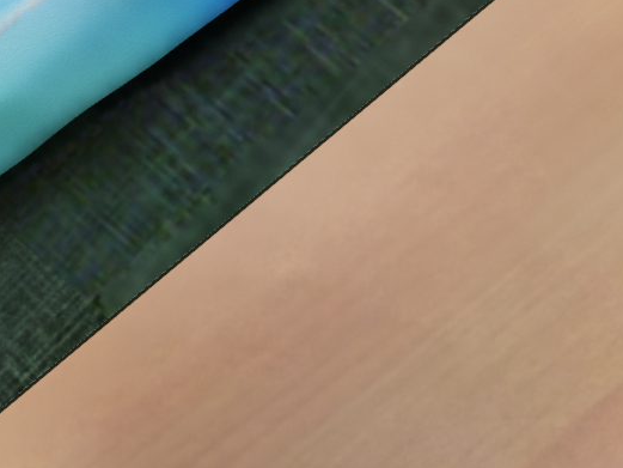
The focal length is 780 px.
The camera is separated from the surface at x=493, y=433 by 145 millimeters.
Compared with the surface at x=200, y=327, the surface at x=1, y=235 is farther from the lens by 478 millimeters.
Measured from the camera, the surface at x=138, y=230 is 624 millimeters away.
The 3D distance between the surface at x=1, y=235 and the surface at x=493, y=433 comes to 564 millimeters.
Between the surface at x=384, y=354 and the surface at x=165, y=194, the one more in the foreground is the surface at x=384, y=354.
